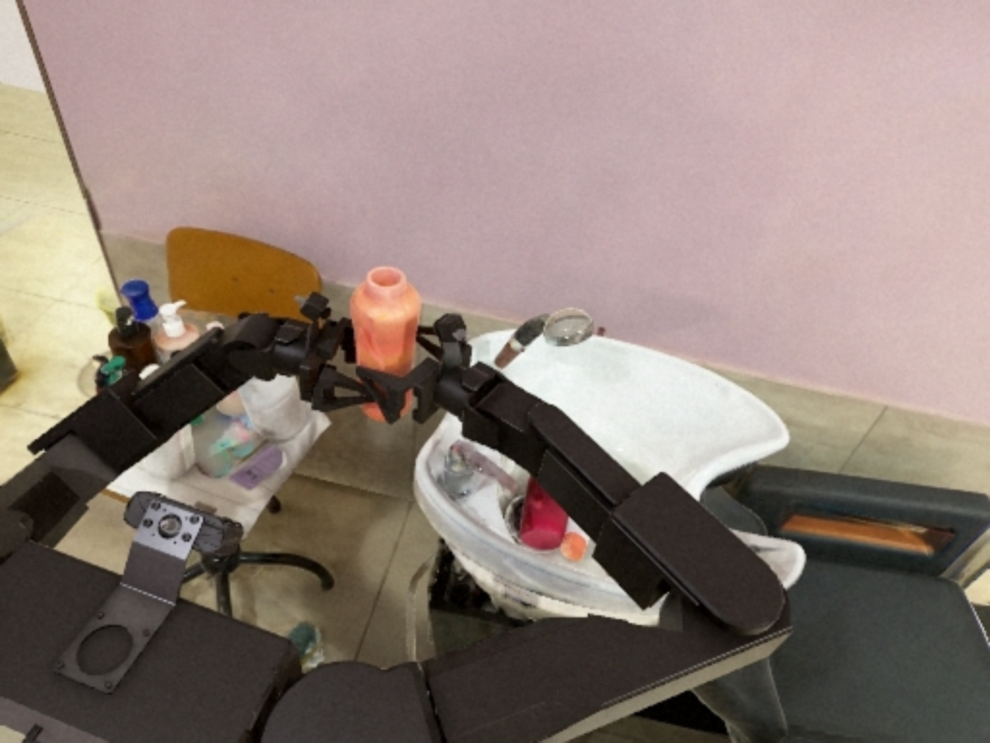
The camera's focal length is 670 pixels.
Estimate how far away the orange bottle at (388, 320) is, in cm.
78.2
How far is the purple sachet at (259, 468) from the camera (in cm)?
130.0
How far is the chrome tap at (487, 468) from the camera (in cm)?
89.6
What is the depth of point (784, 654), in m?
1.291
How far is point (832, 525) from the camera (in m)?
1.439
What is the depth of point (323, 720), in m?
0.504
